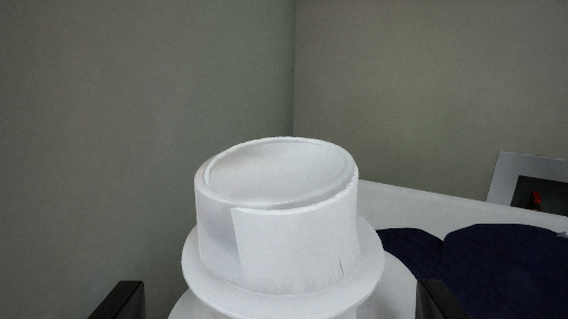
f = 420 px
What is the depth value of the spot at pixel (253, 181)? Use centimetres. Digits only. 13.2
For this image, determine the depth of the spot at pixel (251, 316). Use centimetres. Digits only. 11.4
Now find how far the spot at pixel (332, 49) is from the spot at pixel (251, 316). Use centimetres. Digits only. 74.4
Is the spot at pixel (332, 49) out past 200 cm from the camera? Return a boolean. False
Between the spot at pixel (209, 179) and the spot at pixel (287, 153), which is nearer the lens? spot at pixel (209, 179)
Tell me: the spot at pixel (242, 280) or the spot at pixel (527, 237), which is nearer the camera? spot at pixel (242, 280)
